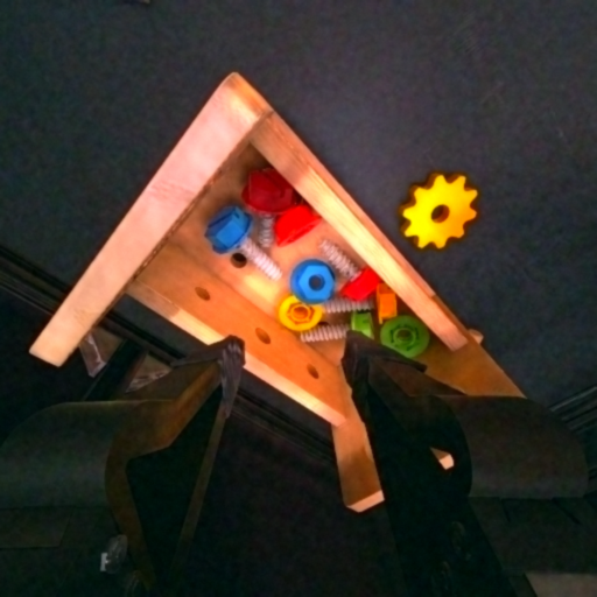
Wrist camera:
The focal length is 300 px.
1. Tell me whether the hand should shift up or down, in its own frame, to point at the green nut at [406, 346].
Go down.
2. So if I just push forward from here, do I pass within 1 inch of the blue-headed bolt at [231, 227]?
no
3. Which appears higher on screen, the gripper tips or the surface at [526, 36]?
In the frame, the surface at [526, 36] appears higher than the gripper tips.
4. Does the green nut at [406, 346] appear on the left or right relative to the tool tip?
Right, judging by the image.
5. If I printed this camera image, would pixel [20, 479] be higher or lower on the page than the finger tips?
In the camera image, pixel [20, 479] appears lower than the finger tips.
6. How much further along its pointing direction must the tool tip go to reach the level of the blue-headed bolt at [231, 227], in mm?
Around 70 millimeters forward.
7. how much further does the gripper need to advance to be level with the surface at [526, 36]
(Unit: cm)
That'd be 10.3 centimeters.
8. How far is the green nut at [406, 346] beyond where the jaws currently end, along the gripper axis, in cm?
The green nut at [406, 346]: 8.4 centimeters.
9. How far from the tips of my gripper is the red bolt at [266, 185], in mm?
approx 96 millimeters
